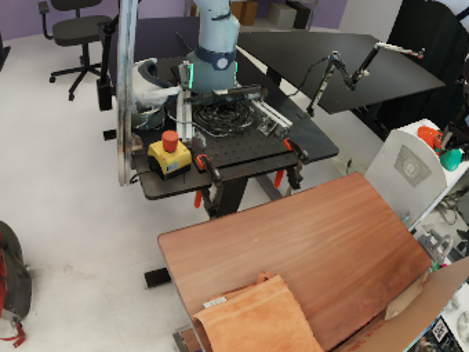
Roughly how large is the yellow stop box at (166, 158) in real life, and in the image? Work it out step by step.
Real size ≈ 9.6 cm
Opposite edges: (150, 169), (184, 146)
Size in the image = sqrt((184 - 150)^2 + (169 - 146)^2) = 41 px
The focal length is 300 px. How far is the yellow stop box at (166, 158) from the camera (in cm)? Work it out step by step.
Distance from the camera = focal length * real size / size in the image = 300 * 9.6 / 41 = 70.2 cm
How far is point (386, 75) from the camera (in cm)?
149.6
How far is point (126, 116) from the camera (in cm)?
67.5
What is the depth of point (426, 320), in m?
0.344
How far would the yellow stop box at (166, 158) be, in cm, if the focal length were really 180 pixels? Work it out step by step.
Distance from the camera = focal length * real size / size in the image = 180 * 9.6 / 41 = 42.1 cm
